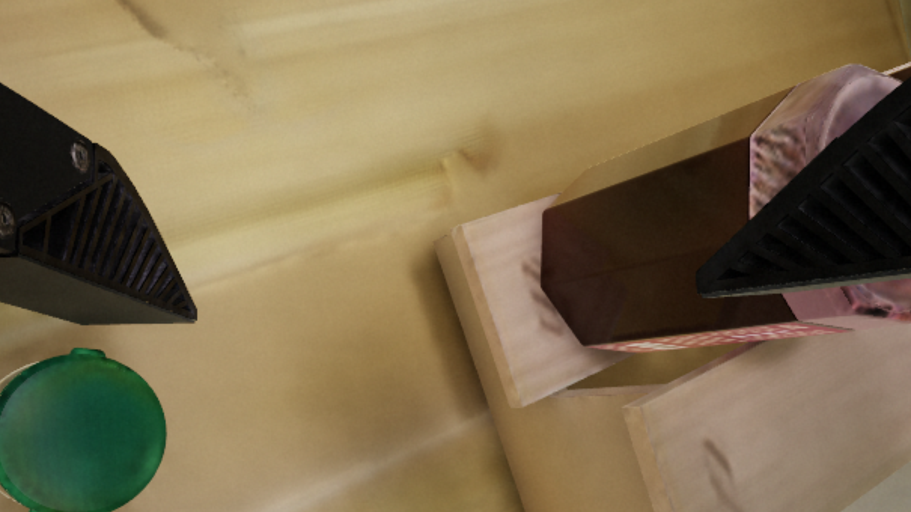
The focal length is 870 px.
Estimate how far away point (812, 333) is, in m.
0.257
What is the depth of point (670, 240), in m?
0.250
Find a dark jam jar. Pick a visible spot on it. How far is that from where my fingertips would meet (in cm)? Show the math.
Where the fingertips would meet: at (149, 452), depth ≈ 19.4 cm
Dark jam jar: at (658, 192), depth ≈ 25.6 cm
Forward = object depth − fingertip depth = 25.6 − 19.4 = 6.2 cm
Right of the fingertips ≈ 12.6 cm
Down from the fingertips ≈ -7.2 cm
Total distance = √(forward² + right² + down²) = √(6.2² + 12.6² + (-7.2)²) = 15.8 cm
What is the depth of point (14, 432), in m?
0.173
